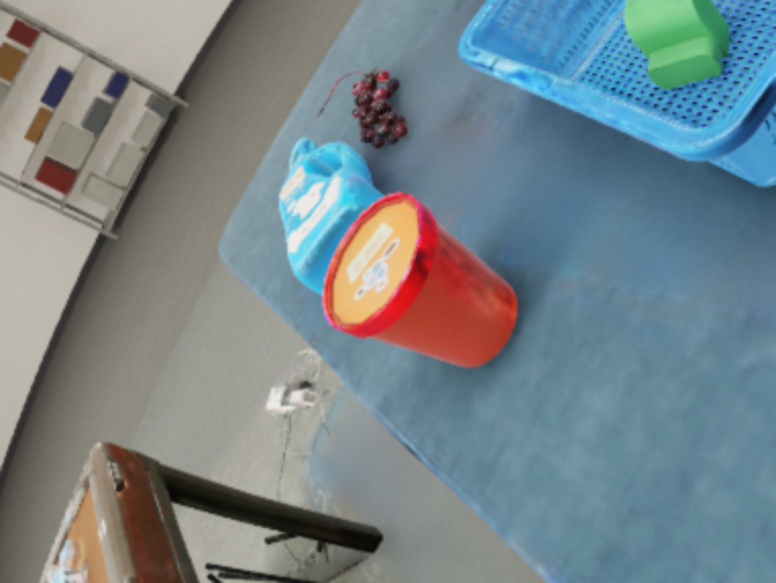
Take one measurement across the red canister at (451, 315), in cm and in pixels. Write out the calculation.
True size: about 8.5 cm
Edges: (429, 356), (482, 262)
Size in the image = sqrt((482 - 429)^2 + (356 - 262)^2) = 108 px
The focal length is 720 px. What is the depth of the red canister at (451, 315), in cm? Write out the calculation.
Depth = focal length * true size / size in the image = 720 * 8.5 / 108 = 56.7 cm
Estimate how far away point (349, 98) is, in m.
1.00
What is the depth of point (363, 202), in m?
0.73
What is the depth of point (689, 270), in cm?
48.2
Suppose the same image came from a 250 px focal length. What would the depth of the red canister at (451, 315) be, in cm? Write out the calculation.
Depth = focal length * true size / size in the image = 250 * 8.5 / 108 = 19.7 cm
